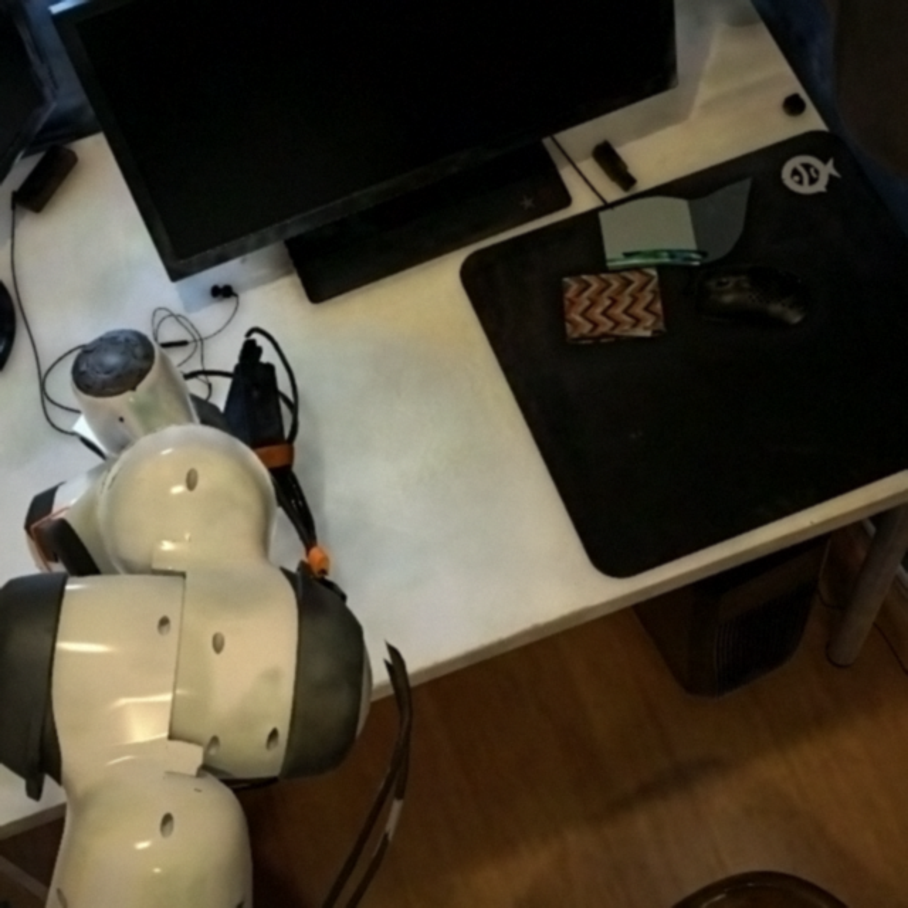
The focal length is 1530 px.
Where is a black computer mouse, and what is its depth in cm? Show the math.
Pixel: (766, 300)
Opposite edges: (695, 288), (809, 298)
Apparent size = √((809 − 695)² + (298 − 288)²) = 114 px
Physical size ≈ 11.6 cm
Depth = focal length × physical size / apparent size = 1530 × 11.6 / 114 = 155.7 cm
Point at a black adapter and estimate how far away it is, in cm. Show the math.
Pixel: (64, 161)
Opposite edges: (23, 208), (67, 148)
Apparent size = √((67 − 23)² + (208 − 148)²) = 74 px
Physical size ≈ 8.5 cm
Depth = focal length × physical size / apparent size = 1530 × 8.5 / 74 = 175.7 cm
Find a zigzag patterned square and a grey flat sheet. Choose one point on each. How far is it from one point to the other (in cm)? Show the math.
Zigzag patterned square: pixel (630, 315), depth ≈ 157.1 cm
Grey flat sheet: pixel (646, 223), depth ≈ 162.7 cm
Difference in the image plane ≈ 10.6 cm
Depth difference = 162.7 − 157.1 = 5.6 cm
Straight-line distance = √(difference in the image plane² + depth difference²) = √(10.6² + 5.6²) = 12.0 cm
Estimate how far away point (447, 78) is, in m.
1.491
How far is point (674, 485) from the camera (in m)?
1.498
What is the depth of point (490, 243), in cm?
164.6
